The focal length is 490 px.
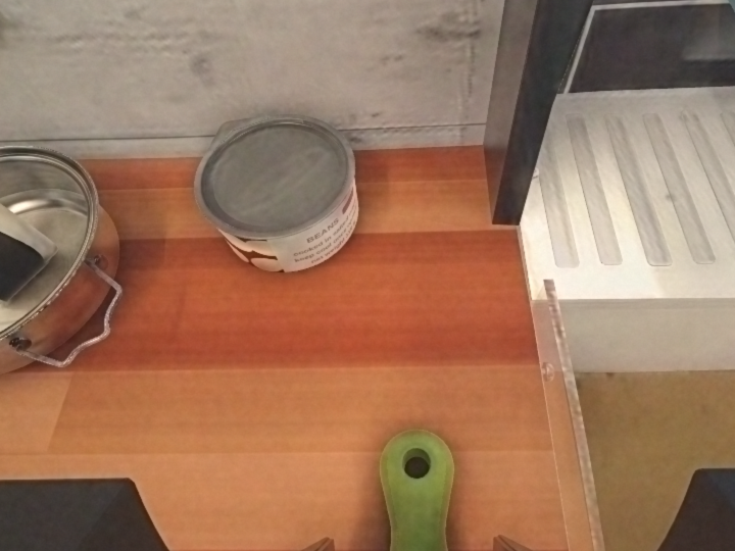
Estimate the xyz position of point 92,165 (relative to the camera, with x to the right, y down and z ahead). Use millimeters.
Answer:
(-136, -56, 250)

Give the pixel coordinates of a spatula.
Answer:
[425, 501]

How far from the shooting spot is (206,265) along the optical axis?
21.6 cm

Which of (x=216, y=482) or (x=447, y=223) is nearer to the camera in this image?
(x=216, y=482)

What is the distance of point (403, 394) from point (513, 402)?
0.040m

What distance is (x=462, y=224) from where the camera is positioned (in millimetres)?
213

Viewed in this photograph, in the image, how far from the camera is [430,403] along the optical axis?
7.08 inches

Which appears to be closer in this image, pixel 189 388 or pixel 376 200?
pixel 189 388

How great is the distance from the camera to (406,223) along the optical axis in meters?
0.216

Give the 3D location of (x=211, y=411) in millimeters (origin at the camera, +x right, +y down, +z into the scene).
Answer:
(-56, 49, 187)

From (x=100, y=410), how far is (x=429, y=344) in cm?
12.4

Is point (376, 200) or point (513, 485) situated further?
point (376, 200)

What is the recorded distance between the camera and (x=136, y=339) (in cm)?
20.4

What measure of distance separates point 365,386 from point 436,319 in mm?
37

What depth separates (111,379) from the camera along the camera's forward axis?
0.647 feet

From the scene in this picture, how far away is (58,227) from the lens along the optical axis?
233 mm

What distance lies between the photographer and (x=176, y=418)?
187 millimetres

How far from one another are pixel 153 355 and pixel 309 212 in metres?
0.083
